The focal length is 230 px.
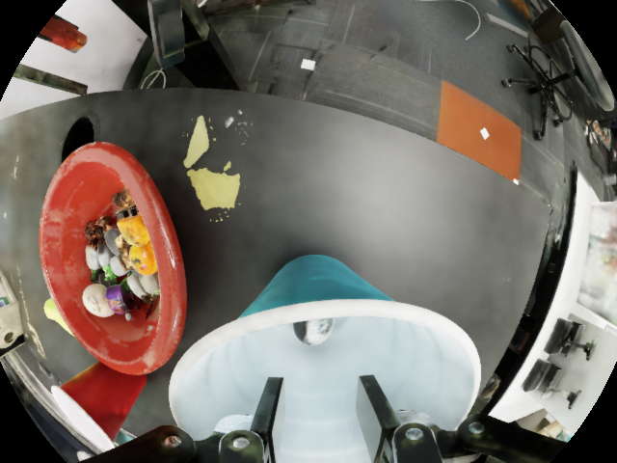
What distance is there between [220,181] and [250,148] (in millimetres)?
32

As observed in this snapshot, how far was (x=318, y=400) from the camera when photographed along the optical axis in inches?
3.98

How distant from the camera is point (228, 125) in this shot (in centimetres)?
14.7

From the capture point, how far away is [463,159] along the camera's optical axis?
0.152 meters

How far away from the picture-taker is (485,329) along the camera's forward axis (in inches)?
6.77

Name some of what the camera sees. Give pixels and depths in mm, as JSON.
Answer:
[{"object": "red cup", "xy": [120, 391], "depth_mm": 123}, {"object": "red bowl", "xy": [130, 341], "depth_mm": 131}]

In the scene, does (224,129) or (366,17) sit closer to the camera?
(224,129)

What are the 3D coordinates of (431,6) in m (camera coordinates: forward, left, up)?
(0.750, -0.728, 1.333)

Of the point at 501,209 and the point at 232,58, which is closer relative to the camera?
the point at 501,209

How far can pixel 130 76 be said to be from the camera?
0.720 m

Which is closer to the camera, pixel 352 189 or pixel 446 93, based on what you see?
pixel 352 189

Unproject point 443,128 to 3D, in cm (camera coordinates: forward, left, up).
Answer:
(84.9, -61.5, 46.6)

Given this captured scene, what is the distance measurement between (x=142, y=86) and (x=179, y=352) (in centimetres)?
129.3

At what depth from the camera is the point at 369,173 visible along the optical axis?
0.153m

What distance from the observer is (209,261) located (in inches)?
6.24

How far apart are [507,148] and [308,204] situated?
4.431 feet

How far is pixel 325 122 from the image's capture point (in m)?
0.148

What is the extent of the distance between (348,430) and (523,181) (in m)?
1.486
